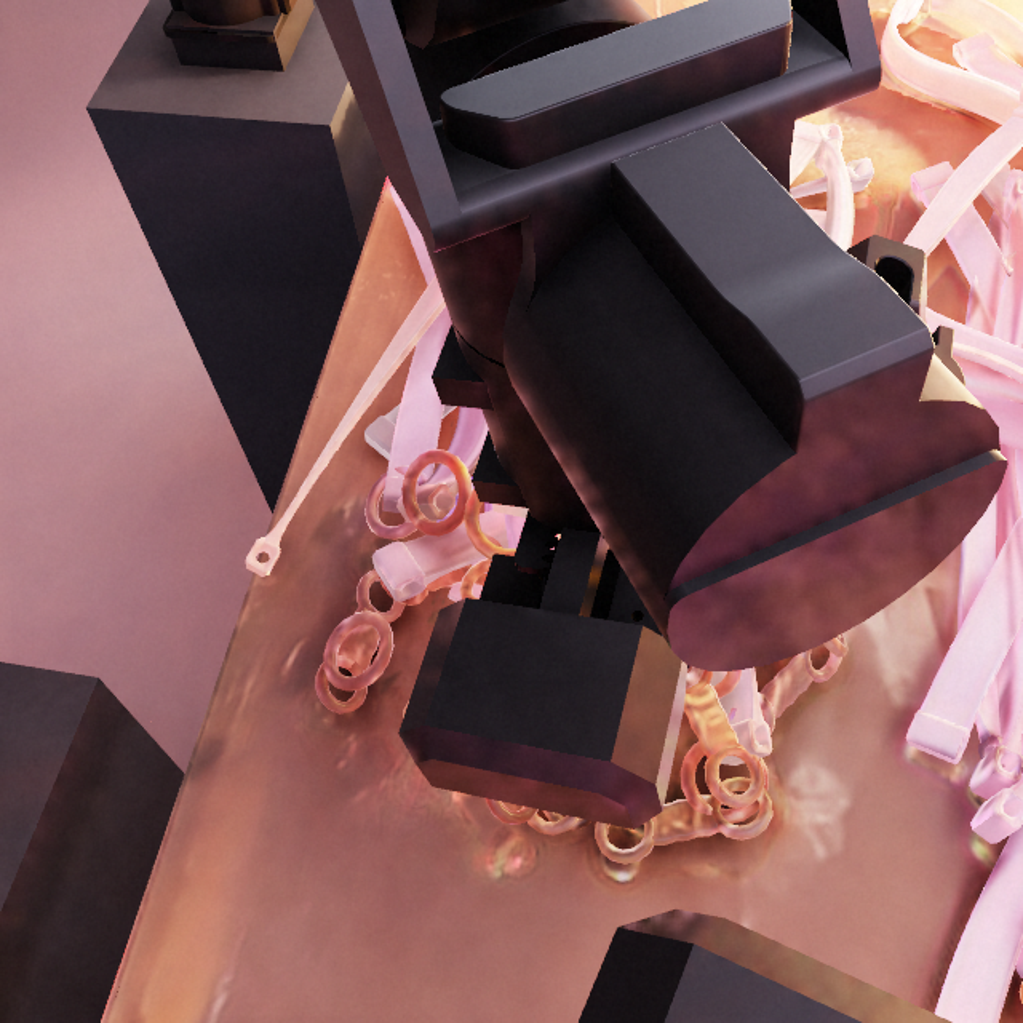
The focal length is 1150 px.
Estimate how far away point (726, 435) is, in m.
0.153
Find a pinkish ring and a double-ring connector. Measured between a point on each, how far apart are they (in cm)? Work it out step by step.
Pinkish ring: at (378, 491), depth: about 43.1 cm
Double-ring connector: at (670, 827), depth: about 37.7 cm
Difference across the image: about 15.1 cm
Depth difference = 43.1 - 37.7 = 5.4 cm
Distance = sqrt(difference across the image^2 + depth difference^2) = sqrt(15.1^2 + 5.4^2) = 16.0 cm
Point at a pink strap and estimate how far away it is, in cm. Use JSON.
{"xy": [927, 77], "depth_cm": 56.8}
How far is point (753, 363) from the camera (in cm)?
14.8
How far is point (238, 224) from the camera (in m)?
0.680
